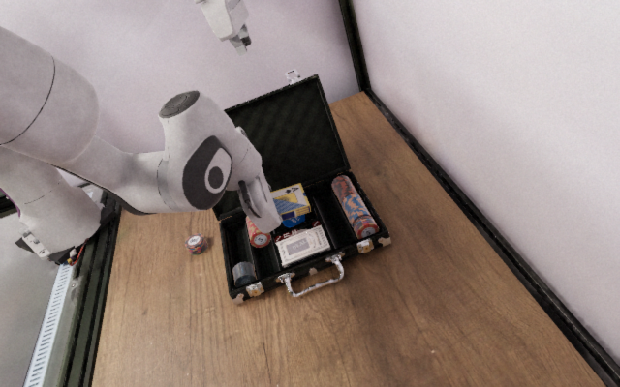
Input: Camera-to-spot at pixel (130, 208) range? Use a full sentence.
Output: The camera sees the spot at pixel (130, 208) at a depth of 71.6 centimetres.
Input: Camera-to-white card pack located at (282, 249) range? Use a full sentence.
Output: The camera sees the white card pack located at (282, 249) at a depth of 85.3 centimetres.
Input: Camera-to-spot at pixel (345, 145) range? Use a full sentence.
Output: The camera sees the spot at pixel (345, 145) at a depth of 110.7 centimetres.
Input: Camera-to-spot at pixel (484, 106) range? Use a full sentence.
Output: The camera sees the spot at pixel (484, 106) at a depth of 69.1 centimetres.
